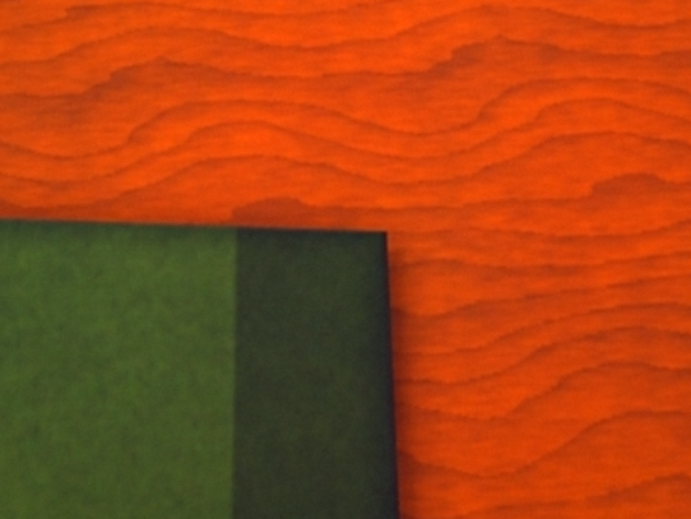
From where the picture was taken, the point at (170,455) is about 10.8 cm away.
The vector from the point at (491,276) to the point at (523,226) has a length of 1.1 cm.
The distance of the point at (422,264) from the point at (601,444) is about 4.1 cm.
The photo places the point at (450,297) at a depth of 12.3 cm.
In this image, the depth of the point at (523,226) is roughly 12.6 cm.
